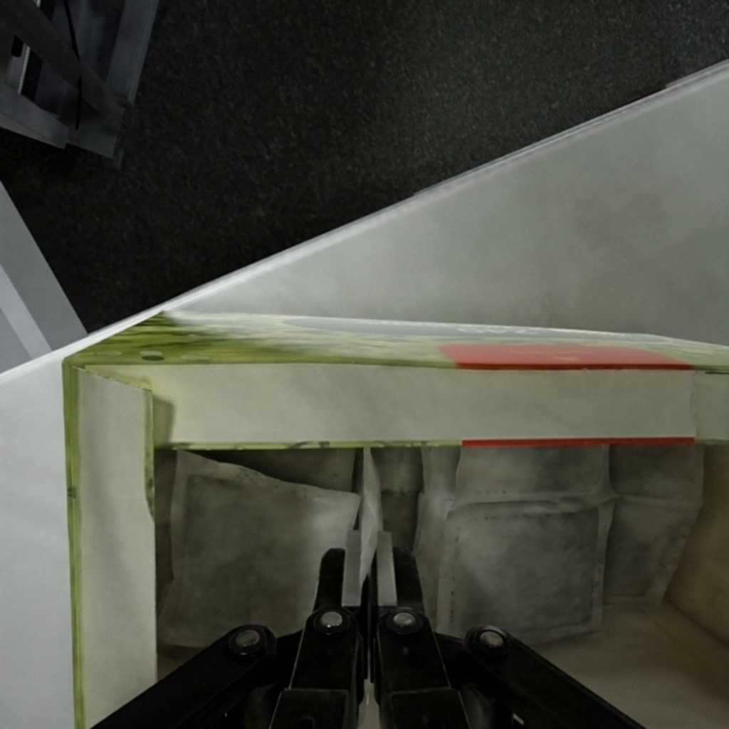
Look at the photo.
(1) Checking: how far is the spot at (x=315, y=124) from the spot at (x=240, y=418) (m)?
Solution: 1.075 metres
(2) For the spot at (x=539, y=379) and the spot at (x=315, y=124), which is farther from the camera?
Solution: the spot at (x=315, y=124)
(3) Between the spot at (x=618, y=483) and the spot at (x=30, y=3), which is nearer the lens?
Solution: the spot at (x=618, y=483)
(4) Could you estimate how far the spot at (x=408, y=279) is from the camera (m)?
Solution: 0.242 metres
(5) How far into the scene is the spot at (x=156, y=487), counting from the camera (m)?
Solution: 0.178 metres
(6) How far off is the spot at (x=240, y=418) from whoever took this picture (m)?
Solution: 0.115 metres
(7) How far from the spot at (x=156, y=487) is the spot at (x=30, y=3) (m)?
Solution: 0.631 metres
